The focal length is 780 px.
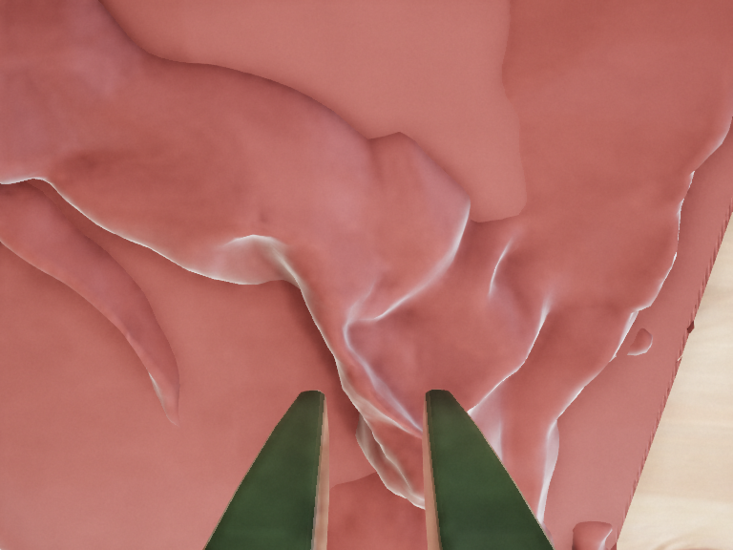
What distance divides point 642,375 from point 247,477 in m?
0.15

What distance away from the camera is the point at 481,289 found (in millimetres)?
180

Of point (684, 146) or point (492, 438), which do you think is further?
point (492, 438)

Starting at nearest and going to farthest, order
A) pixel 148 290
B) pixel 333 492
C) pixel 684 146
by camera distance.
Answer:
pixel 684 146, pixel 148 290, pixel 333 492

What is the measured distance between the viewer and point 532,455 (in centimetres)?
22.5

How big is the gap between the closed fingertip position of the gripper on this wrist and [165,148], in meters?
0.07

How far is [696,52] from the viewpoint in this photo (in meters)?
0.15

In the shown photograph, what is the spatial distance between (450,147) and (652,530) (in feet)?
0.62

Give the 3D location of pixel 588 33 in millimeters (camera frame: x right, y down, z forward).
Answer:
(43, -47, 150)

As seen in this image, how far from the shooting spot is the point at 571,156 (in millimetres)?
172

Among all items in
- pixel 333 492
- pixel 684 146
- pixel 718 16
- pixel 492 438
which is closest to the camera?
pixel 718 16

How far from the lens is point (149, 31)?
0.490ft

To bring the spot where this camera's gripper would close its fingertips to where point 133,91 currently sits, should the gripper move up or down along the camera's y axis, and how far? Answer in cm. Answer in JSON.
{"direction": "up", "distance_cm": 6.1}

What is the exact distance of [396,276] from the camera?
174 millimetres

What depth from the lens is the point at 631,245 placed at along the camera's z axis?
18.4cm

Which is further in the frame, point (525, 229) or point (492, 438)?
point (492, 438)

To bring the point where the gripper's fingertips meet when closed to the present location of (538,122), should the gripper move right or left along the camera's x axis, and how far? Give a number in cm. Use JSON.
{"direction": "right", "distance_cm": 3.6}

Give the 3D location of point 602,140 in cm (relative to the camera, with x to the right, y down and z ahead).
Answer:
(5.1, -2.9, 16.9)

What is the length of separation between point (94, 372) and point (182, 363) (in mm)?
25

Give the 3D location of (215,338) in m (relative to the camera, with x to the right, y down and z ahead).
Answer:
(-0.038, 0.016, 0.197)

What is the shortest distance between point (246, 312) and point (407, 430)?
0.05 metres

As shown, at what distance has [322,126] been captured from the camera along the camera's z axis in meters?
0.16

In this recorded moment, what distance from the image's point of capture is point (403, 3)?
0.493ft

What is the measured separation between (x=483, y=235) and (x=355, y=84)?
4.8 centimetres

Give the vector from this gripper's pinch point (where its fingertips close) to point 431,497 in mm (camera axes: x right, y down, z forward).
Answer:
(8, 3, -18)

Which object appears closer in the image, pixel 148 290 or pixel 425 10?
pixel 425 10

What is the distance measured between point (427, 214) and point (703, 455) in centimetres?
15.6
